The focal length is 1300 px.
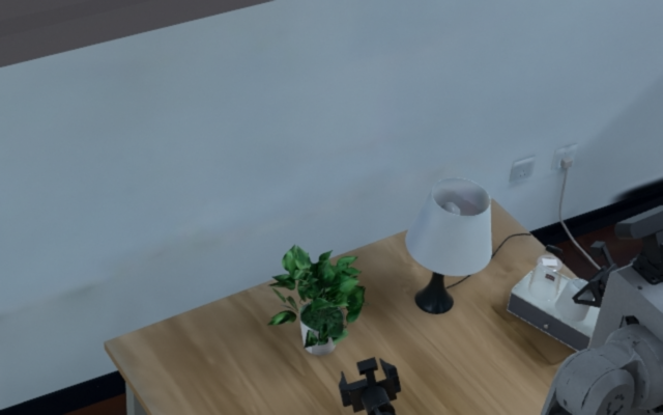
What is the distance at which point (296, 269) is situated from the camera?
9.913ft

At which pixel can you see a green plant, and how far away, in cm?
[339, 287], 301.8 cm

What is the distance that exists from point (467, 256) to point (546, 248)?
1.548 ft

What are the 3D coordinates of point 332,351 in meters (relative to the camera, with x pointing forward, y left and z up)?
(3.152, -0.001, -0.347)

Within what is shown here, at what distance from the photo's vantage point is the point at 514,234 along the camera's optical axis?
3.503m

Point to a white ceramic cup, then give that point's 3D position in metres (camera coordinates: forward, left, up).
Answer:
(573,310), at (3.098, -0.575, -0.245)

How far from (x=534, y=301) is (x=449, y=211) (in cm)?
34.4

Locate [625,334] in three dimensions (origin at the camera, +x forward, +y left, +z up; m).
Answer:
(2.360, -0.532, -0.230)

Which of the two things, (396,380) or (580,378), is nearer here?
(580,378)

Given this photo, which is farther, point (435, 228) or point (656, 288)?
point (435, 228)

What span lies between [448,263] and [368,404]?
0.425 metres

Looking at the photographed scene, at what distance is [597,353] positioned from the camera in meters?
2.335

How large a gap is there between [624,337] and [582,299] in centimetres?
72.9

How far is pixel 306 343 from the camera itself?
9.927ft

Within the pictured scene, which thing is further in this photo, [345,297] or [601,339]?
[345,297]

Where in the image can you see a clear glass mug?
(552, 271)

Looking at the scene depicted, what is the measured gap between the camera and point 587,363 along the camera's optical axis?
230.8 cm

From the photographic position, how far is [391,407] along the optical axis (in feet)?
9.354

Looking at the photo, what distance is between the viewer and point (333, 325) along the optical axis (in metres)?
3.068

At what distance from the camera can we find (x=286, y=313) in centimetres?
304.7
